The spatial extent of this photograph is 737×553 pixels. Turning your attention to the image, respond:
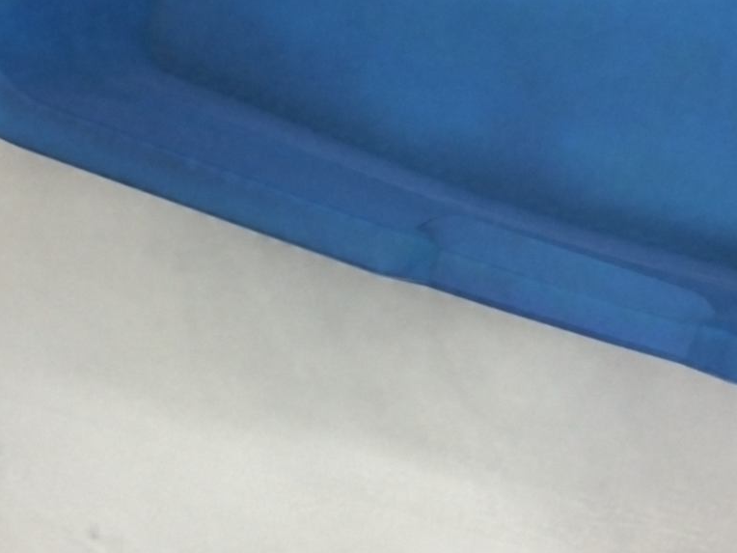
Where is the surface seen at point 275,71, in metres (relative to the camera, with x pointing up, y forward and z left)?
(0.063, 0.268, 0.029)

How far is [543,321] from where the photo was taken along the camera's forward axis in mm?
215

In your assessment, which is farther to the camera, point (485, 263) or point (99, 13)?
point (99, 13)

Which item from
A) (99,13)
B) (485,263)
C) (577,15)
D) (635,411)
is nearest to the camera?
(485,263)

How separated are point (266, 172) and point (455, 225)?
4.7 centimetres

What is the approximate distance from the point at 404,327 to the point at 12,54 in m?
0.142

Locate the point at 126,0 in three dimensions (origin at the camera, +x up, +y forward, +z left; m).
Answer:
(0.079, 0.249, 0.069)

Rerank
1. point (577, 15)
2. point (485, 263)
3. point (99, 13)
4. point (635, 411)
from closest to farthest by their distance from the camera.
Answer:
point (485, 263), point (99, 13), point (577, 15), point (635, 411)

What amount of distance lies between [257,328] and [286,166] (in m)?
0.078

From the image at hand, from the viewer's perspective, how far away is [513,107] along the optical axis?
270 millimetres

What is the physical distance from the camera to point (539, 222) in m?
0.261

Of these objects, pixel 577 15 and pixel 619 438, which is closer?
pixel 577 15

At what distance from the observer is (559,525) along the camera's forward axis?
291 millimetres

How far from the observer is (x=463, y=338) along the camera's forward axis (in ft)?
0.926

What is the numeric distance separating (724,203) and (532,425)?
0.307 feet

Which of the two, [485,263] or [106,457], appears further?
[106,457]

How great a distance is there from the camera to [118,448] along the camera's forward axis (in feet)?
0.943

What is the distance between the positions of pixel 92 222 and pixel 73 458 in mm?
79

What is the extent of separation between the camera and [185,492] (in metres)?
0.290

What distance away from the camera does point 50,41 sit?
218 mm

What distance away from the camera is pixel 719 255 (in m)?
0.276

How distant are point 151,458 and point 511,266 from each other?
14.6 centimetres

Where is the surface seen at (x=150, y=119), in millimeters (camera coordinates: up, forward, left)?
(39, 213, 54)
